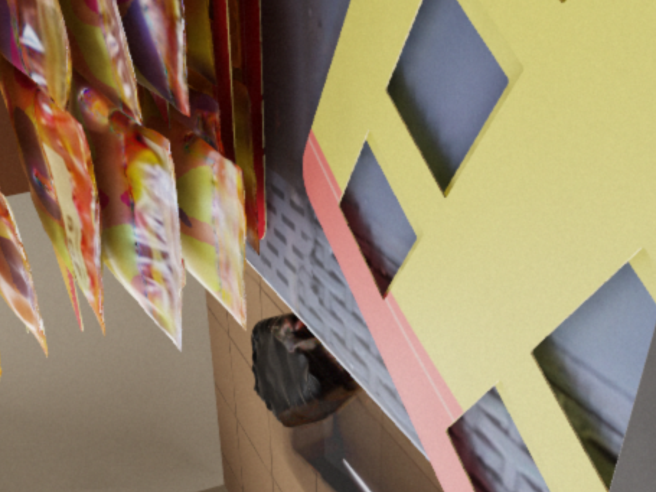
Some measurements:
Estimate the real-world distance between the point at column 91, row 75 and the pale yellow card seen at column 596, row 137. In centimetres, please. about 16.2 centimetres
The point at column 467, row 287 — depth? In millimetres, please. about 190 millimetres
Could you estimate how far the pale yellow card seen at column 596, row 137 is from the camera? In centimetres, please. about 14.6 centimetres
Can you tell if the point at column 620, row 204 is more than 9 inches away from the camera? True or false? false
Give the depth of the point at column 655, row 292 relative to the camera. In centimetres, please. about 14.3 centimetres
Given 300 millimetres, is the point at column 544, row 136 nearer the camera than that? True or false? true
